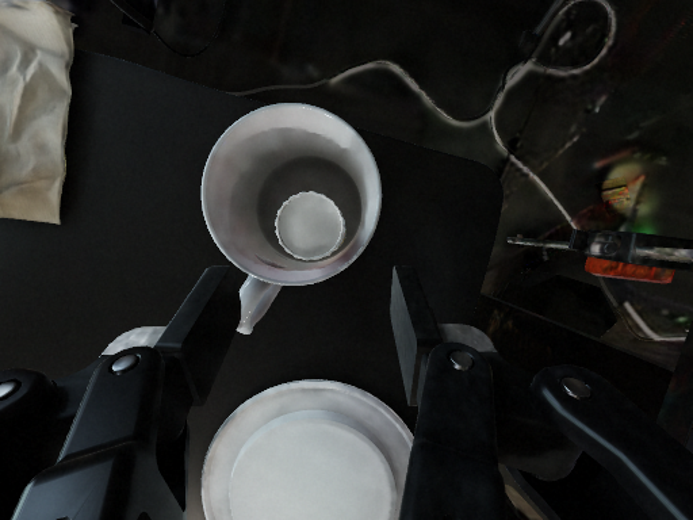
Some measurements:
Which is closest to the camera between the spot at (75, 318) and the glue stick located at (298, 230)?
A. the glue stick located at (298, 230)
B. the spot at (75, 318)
A

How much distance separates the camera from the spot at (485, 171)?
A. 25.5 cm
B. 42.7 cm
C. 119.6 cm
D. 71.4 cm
A

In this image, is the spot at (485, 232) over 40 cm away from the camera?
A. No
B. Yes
A

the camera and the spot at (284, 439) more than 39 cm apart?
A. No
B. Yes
A

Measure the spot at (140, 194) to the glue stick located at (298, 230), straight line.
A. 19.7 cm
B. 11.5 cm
A

